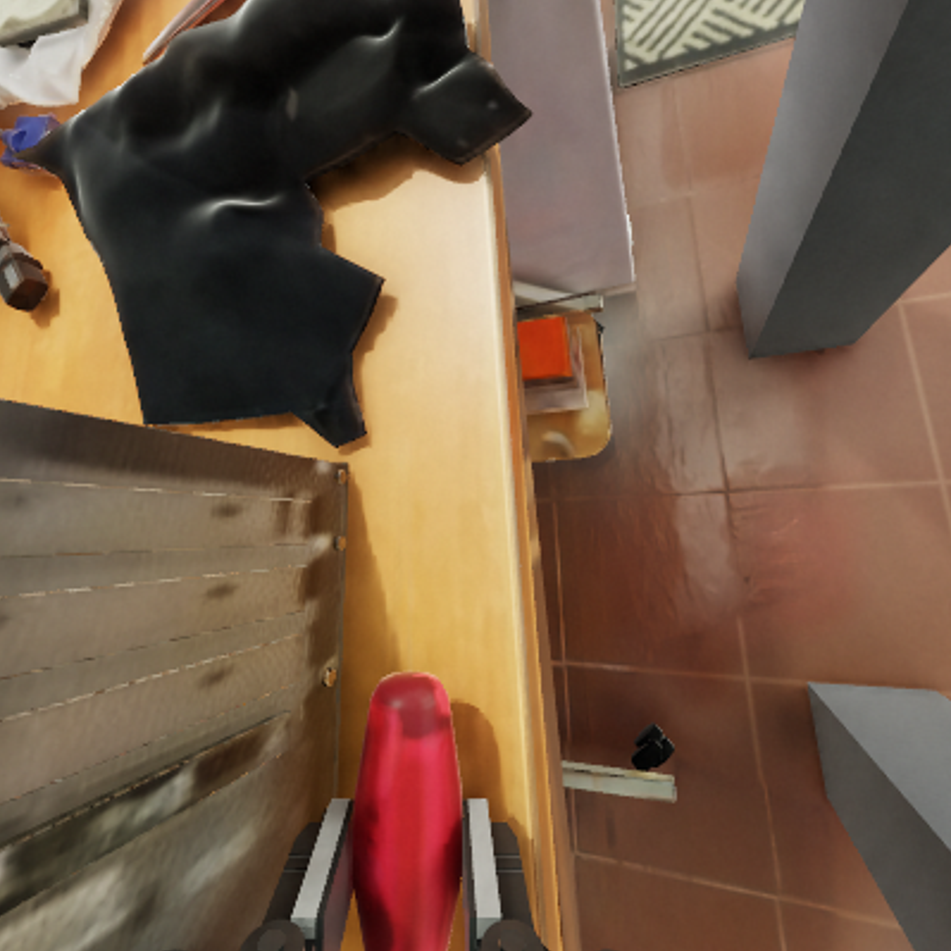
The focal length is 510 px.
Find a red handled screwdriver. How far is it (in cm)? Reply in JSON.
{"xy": [396, 875], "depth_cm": 12.4}
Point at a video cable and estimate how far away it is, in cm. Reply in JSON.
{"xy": [15, 139], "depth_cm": 31.3}
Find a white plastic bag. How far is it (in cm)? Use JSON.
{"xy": [60, 79], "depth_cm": 32.2}
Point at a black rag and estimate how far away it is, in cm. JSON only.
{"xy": [172, 206], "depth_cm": 21.6}
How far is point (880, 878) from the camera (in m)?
0.50
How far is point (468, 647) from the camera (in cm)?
16.3
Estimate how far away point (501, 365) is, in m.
0.18
